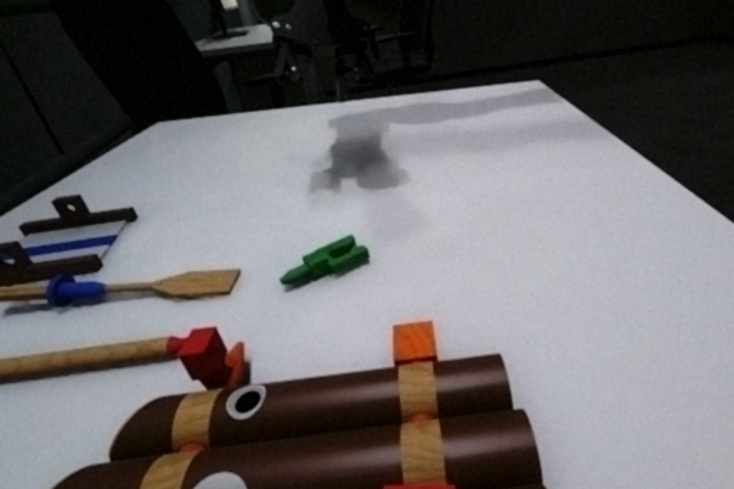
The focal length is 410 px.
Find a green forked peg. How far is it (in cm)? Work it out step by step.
Pixel: (316, 264)
Edge pixels: (280, 283), (360, 245)
Apparent span = √((360 - 280)² + (283 - 245)²) = 89 px
True span ≈ 6.2 cm
Depth = focal length · true span / apparent span = 410 · 6.2 / 89 = 28.6 cm
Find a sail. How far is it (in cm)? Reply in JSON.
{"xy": [72, 248], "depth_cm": 36.8}
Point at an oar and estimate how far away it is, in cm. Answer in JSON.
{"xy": [60, 290], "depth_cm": 29.4}
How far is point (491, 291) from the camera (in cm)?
27.2
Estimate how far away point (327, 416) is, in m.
0.179
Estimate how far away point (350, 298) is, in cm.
27.9
